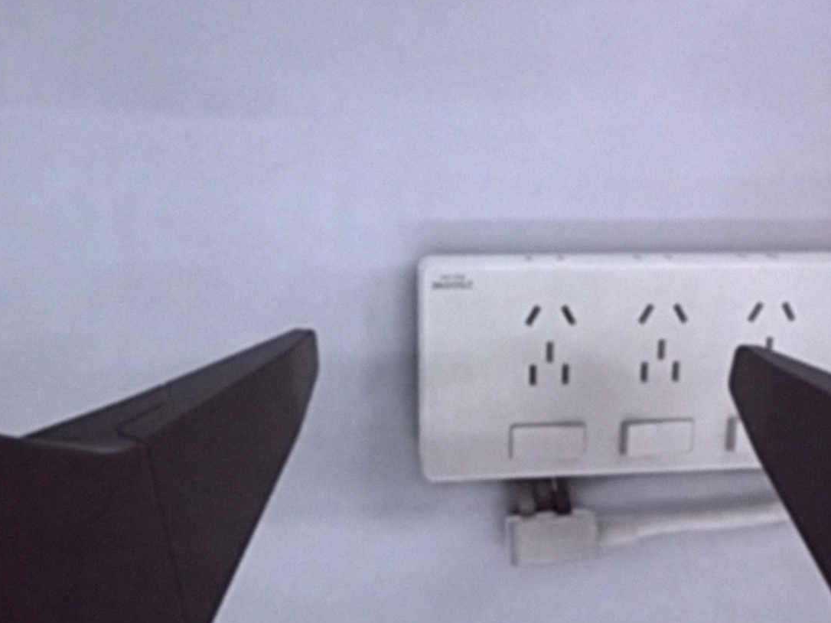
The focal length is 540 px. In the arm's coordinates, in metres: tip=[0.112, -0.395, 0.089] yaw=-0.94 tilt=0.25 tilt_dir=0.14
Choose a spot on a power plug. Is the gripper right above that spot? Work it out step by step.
Power plug: pixel (542, 531)
Going straight down, the gripper lands at: (475, 291)
Gap right in the image ≈ 0.029 m
Gap up in the image ≈ -0.091 m
Image right, in the arm's axes = (cos(yaw), sin(yaw)) = (cos(-0.94), sin(-0.94)) = (0.590, -0.808)
Image up, in the arm's axes = (-sin(yaw), cos(yaw)) = (0.808, 0.590)
Move = gap right × image right + gap up × image up = 0.029 × (0.590, -0.808) + (-0.091) × (0.808, 0.590) = (-0.056, -0.077) m
New position = tip + move = (0.112, -0.395) + (-0.056, -0.077) = (0.056, -0.472) m
Length of the move = √((-0.056)² + (-0.077)²) = 0.095 m
Lined up (within 0.02 m)? 0.095 ≥ 0.02, so no
